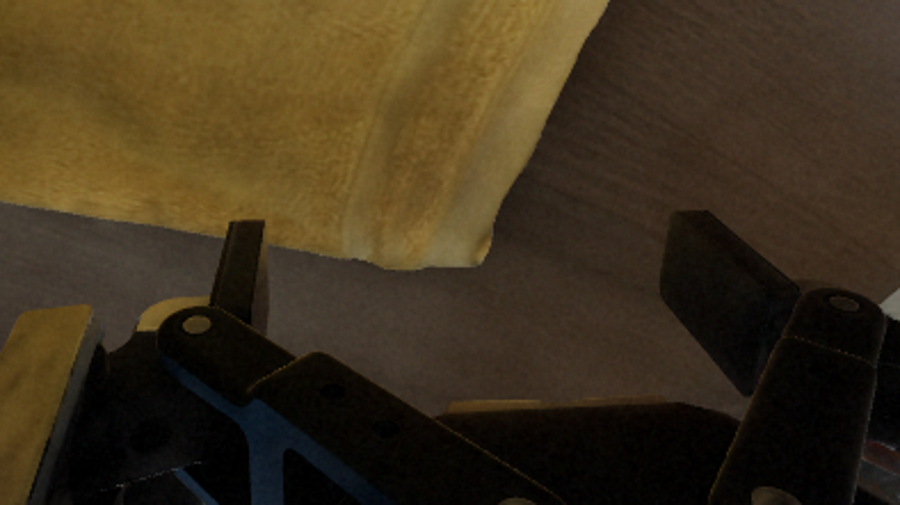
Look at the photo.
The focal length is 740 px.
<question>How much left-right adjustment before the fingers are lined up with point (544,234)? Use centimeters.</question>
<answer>4.0 right</answer>
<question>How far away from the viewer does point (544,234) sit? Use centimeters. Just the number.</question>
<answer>23.9</answer>
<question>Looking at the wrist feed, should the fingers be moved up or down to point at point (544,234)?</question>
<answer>down</answer>
